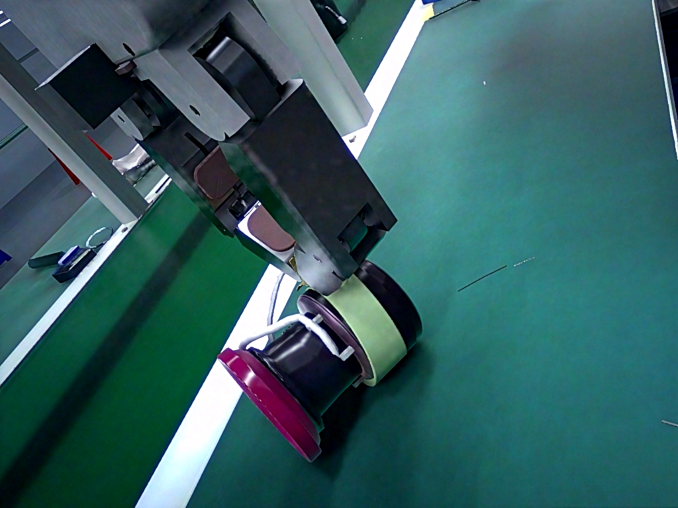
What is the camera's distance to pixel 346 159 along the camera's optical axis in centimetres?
23.2

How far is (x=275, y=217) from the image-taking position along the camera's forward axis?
24.7 centimetres

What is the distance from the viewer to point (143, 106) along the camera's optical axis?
0.973 feet

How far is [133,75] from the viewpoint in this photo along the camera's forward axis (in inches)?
11.54

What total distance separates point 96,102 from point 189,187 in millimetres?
97

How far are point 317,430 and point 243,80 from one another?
186 mm

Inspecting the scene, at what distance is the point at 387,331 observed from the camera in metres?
0.31

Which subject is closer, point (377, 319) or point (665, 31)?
point (377, 319)

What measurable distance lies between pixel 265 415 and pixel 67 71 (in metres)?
0.22

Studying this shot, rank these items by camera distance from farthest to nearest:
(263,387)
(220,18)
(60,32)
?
(263,387) → (60,32) → (220,18)

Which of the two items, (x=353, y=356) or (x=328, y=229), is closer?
(x=328, y=229)

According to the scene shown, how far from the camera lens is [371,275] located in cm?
31.8

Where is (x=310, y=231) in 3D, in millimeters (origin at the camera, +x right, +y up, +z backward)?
(-11, 9, -231)

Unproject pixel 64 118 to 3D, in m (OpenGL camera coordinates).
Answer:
(-0.116, 0.058, -0.248)

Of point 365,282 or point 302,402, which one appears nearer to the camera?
point 302,402

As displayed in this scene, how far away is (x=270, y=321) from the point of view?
351mm

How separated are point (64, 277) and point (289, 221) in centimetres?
73.1

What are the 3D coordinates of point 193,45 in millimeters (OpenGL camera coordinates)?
(-49, 70, -196)

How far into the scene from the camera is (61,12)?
216 millimetres

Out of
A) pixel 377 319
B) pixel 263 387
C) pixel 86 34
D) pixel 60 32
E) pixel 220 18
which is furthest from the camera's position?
pixel 377 319

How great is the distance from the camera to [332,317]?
307 millimetres

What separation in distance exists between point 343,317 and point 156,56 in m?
0.16
